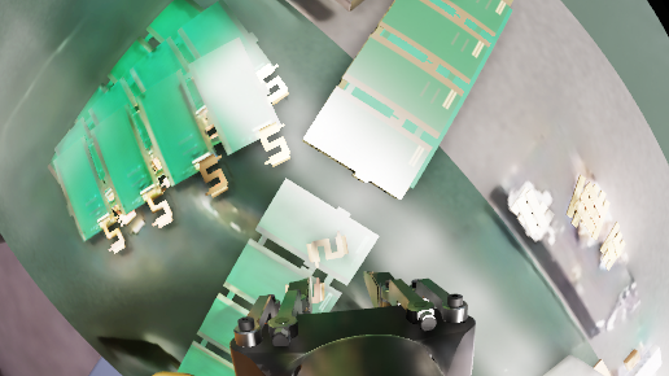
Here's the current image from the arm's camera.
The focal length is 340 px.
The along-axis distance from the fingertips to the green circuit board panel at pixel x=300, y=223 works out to 1.6 centimeters.
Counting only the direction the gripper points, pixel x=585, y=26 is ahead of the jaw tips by 1.3 centimeters.
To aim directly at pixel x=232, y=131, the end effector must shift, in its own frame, up.
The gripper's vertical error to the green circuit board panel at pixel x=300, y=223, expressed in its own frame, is 3.6 centimeters up.
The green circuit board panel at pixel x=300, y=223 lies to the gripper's left.
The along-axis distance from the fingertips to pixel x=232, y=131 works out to 1.2 centimeters.
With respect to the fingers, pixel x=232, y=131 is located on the left.
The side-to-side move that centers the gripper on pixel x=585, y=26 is 24.9 centimeters right.
